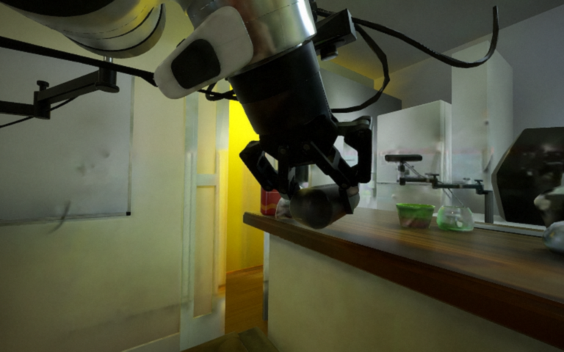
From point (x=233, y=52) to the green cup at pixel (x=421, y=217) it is 19 inches.
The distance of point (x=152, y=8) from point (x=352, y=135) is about 7 inches.
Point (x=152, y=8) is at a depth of 6 inches.
